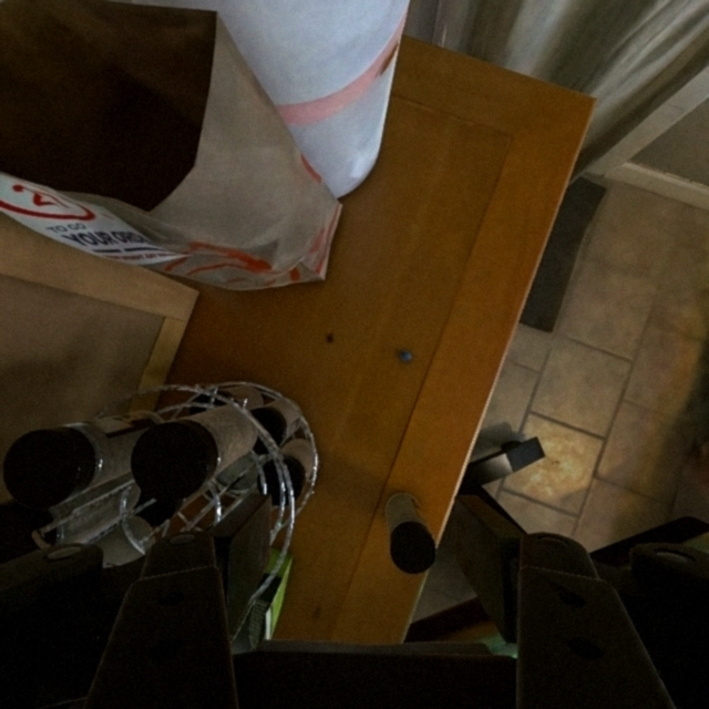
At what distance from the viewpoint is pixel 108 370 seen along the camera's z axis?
33.2cm

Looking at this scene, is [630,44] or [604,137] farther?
[604,137]

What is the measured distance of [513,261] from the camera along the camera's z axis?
1.359 feet

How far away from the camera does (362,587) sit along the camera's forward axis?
0.407 m

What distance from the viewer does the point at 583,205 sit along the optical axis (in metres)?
1.289

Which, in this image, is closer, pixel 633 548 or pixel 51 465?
pixel 633 548

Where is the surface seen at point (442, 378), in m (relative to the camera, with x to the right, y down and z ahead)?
(0.108, 0.029, 0.412)

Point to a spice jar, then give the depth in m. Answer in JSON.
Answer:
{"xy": [406, 512], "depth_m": 0.354}

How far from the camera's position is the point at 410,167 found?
42.2 centimetres

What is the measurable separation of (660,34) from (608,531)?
146.8 centimetres

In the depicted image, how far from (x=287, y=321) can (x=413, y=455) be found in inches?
8.96

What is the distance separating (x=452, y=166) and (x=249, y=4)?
0.316m

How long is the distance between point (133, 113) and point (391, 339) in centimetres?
31.1

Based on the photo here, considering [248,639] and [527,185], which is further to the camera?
[527,185]

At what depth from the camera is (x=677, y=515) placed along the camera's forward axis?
1.212m

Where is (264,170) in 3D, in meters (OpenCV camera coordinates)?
(-0.055, -0.113, 0.205)

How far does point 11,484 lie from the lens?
0.617 feet

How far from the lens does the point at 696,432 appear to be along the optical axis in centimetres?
125.5

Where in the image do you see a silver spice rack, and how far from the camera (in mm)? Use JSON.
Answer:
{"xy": [247, 465], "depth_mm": 408}
